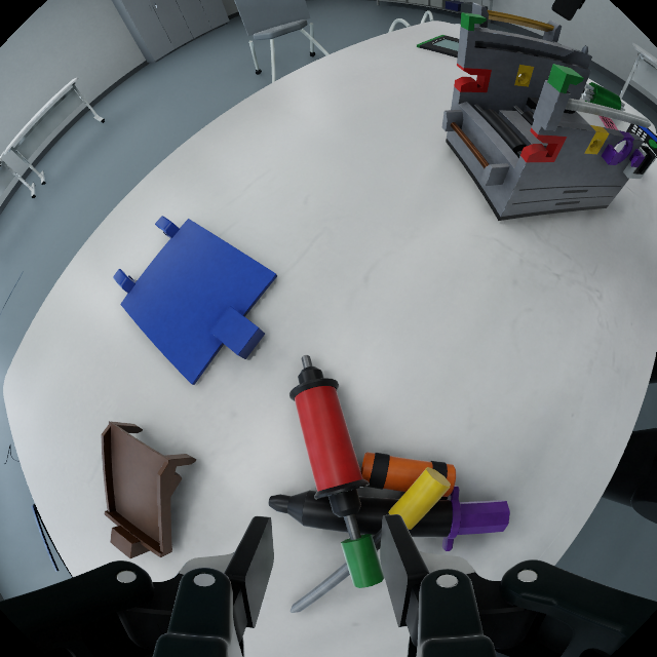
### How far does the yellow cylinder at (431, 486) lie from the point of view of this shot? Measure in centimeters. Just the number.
12.5

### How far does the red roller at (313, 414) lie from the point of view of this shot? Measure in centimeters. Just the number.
15.9

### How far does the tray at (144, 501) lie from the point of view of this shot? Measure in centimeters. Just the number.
16.4

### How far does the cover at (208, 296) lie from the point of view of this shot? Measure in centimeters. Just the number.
22.3

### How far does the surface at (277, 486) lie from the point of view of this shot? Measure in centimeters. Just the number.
17.8

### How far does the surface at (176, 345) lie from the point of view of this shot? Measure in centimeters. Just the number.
21.4

